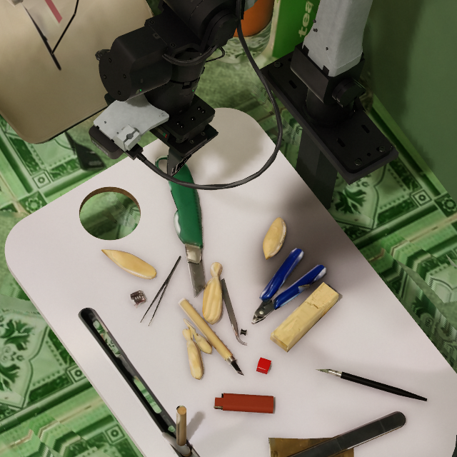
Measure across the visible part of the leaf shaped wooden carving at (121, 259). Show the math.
True size ≈ 7.8 cm
Edges: (101, 249), (155, 276)
Apparent size = √((155 - 101)² + (276 - 249)²) = 60 px
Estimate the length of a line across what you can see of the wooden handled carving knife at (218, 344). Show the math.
True size ≈ 12.6 cm
Edges: (180, 300), (244, 375)
Apparent size = √((244 - 180)² + (375 - 300)²) = 99 px
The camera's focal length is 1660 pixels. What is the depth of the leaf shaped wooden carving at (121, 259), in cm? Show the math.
Distance = focal length × true size / apparent size = 1660 × 7.8 / 60 = 215.8 cm
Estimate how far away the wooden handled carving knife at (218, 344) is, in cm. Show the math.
Distance = focal length × true size / apparent size = 1660 × 12.6 / 99 = 211.3 cm
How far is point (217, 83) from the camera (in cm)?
256.7
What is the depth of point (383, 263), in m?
2.409
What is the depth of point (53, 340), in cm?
235.9
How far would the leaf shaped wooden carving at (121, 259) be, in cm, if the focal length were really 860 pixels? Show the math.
Distance = focal length × true size / apparent size = 860 × 7.8 / 60 = 111.8 cm
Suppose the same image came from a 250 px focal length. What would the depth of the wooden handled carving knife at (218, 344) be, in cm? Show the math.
Distance = focal length × true size / apparent size = 250 × 12.6 / 99 = 31.8 cm
